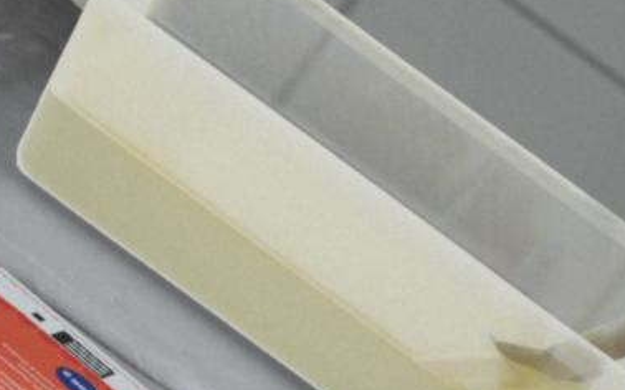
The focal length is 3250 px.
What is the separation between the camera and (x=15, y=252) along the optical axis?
3.583 ft

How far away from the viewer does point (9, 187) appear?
3.737 ft

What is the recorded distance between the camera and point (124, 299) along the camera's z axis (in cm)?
111.7

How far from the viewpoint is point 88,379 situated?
1028 millimetres

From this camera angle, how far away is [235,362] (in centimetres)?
113.2

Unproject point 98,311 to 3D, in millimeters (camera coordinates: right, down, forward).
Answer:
(-72, 39, 1093)

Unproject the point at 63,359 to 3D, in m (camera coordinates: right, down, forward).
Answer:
(-0.079, 0.052, 1.029)

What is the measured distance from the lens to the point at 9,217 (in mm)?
1115

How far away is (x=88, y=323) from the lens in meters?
1.08

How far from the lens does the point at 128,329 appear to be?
3.595ft

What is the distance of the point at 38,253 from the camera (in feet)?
3.62
